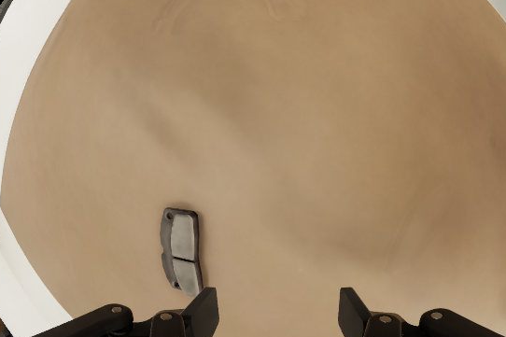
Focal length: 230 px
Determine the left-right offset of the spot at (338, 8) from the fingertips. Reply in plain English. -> The left/right gap between the gripper fingers and the spot at (338, 8) measures 2.2 inches right.
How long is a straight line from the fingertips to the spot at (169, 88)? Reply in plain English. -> The gap from the gripper tips to the spot at (169, 88) is around 7.8 inches.
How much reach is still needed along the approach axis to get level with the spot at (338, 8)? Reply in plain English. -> Along the gripper's pointing direction, the spot at (338, 8) lies ahead of the fingertips by 1.6 inches.
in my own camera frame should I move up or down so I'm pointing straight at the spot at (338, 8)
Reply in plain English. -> In image space, the end effector points at the spot at (338, 8) after moving up.
